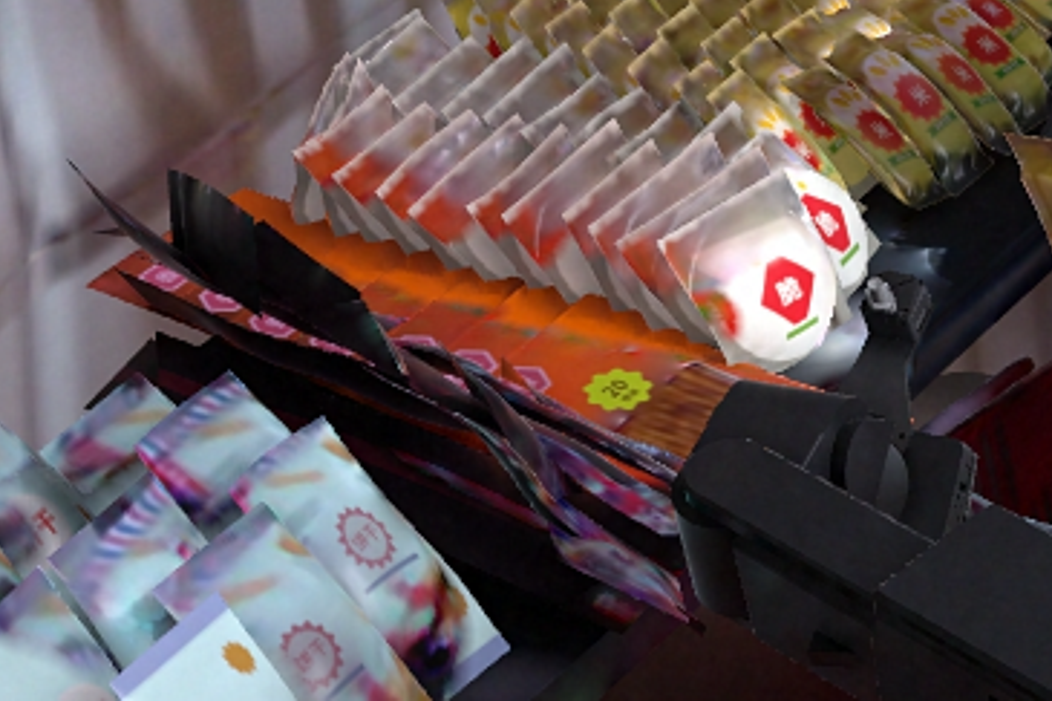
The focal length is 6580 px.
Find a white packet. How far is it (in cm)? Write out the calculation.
Pixel: (298, 488)
Endpoints: (271, 449), (468, 683)
Apparent span = sqrt((468 - 271)^2 + (683 - 449)^2) = 306 px
Physical span: about 15.4 cm
Depth = focal length * physical span / apparent span = 6580 * 15.4 / 306 = 331.2 cm
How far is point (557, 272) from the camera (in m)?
3.587
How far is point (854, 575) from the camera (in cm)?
293.8
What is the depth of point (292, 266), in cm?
343.2
